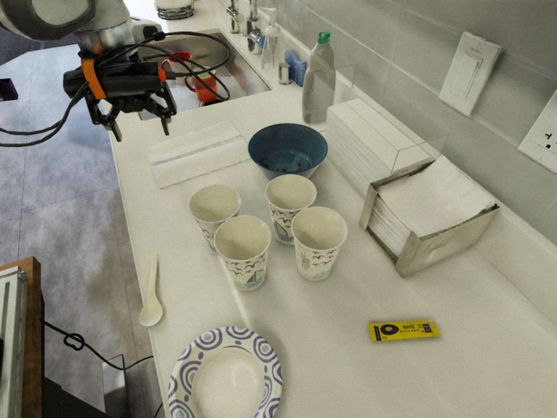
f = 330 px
> Estimate the distance between the camera and the metal napkin holder located at x=457, y=235.
A. 32.9 in
B. 21.9 in
B.
> Can you tell how far the spot at pixel x=104, y=153 is from the camera?
A. 86.7 in
B. 52.9 in
C. 32.3 in
D. 19.7 in
A.
> From this vantage point, how far off is the small chrome faucet located at x=232, y=9?
A. 50.3 in
B. 25.6 in
A.
> For this image, determine the depth of the coffee cup located at x=284, y=193.
A. 12.2 in
B. 24.8 in
C. 6.0 in
B.
> Which has more distance from the camera: the folded paper towel located at x=210, y=153 or the spoon located at x=150, y=308?
A. the folded paper towel
B. the spoon
A.
> I'd like the distance from the camera to the spot at pixel x=446, y=255.
A. 23.8 in
B. 97.5 in
C. 48.1 in
A.
> Which sits further from the lens, the spot at pixel x=49, y=277 or the spot at pixel x=302, y=219?
A. the spot at pixel x=302, y=219
B. the spot at pixel x=49, y=277
B.
> farther from camera: the spot at pixel x=200, y=98 or the spot at pixel x=308, y=0?
A. the spot at pixel x=200, y=98
B. the spot at pixel x=308, y=0
A.
